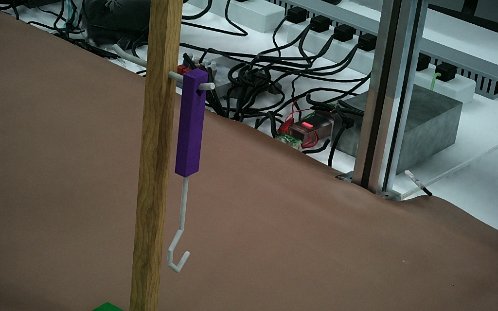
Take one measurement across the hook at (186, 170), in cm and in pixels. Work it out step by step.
Actual size ≈ 2.1 cm
Endpoints: (175, 169), (197, 171)
Size in the image = √((197 - 175)² + (171 - 169)²) = 22 px
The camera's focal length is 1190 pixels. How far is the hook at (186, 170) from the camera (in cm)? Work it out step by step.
Depth = focal length × actual size / size in the image = 1190 × 2.1 / 22 = 113.6 cm
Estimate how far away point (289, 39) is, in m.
2.020
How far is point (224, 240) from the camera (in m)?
1.397
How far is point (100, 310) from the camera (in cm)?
122.3
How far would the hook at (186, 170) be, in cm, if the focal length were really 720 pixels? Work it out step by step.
Depth = focal length × actual size / size in the image = 720 × 2.1 / 22 = 68.7 cm
